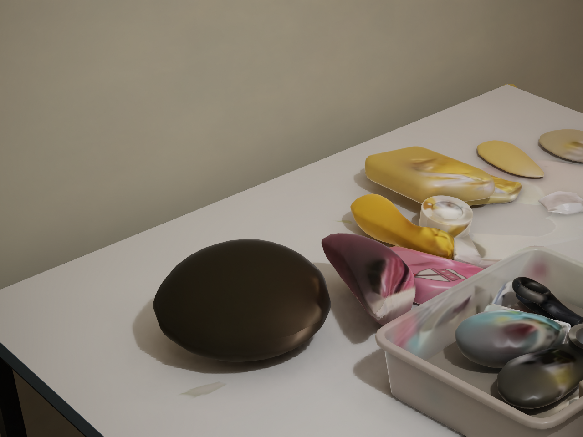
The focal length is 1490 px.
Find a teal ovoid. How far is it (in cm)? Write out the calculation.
Position in the image: (506, 328)
Opposite edges: (461, 352), (547, 317)
Size in pixels = √((547 − 461)² + (352 − 317)²) = 93 px
Actual size ≈ 11.9 cm
Depth = focal length × actual size / size in pixels = 1490 × 11.9 / 93 = 190.7 cm
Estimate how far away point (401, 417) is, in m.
1.89
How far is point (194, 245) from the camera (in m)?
2.34
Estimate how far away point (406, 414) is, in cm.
189.2
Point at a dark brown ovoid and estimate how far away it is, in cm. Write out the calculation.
Position in the image: (255, 319)
Opposite edges: (158, 322), (325, 280)
Size in pixels = √((325 − 158)² + (322 − 280)²) = 172 px
Actual size ≈ 23.1 cm
Depth = focal length × actual size / size in pixels = 1490 × 23.1 / 172 = 200.1 cm
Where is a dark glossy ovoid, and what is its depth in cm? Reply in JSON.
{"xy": [534, 381], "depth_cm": 180.2}
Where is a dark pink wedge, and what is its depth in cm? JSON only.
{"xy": [382, 267], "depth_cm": 201.2}
